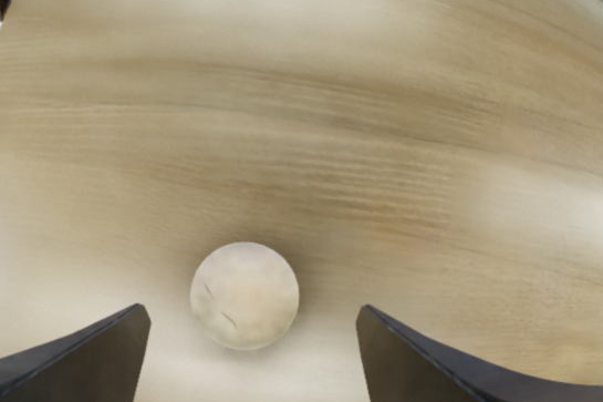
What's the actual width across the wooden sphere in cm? 3.9 centimeters.
